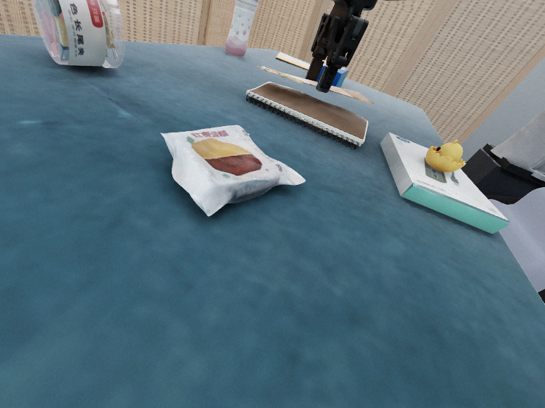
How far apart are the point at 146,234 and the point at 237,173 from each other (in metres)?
0.078

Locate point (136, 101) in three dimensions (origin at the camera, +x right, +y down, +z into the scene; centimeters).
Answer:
(-16.5, -12.4, 26.9)

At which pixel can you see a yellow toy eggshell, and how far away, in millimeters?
(431, 154), 362 millimeters

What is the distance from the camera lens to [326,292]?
158mm

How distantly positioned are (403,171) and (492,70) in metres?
1.489

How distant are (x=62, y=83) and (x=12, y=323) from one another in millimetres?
276

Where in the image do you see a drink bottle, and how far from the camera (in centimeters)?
[241,11], 63.4 centimeters

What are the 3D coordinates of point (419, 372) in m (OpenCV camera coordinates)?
(0.077, 0.091, 0.141)

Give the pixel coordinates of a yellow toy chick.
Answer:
[456, 154]

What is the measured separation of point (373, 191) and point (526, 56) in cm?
159.5

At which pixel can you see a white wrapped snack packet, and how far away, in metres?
(228, 171), 0.177 metres

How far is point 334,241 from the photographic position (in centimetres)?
20.0

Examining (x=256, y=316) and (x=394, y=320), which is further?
(x=394, y=320)

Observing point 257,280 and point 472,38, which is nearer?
point 257,280

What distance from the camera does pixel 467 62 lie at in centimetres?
134.9

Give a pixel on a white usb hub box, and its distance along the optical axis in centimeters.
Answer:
(454, 202), 29.9 centimeters

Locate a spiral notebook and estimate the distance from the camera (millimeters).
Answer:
(338,122), 412 millimeters

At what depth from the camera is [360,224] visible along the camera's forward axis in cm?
23.4

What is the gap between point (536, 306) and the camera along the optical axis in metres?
0.232

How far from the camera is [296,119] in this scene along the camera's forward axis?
0.402 metres

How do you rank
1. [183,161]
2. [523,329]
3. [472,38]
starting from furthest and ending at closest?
[472,38]
[523,329]
[183,161]

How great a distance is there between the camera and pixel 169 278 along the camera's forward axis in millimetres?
124

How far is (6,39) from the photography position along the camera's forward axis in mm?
278
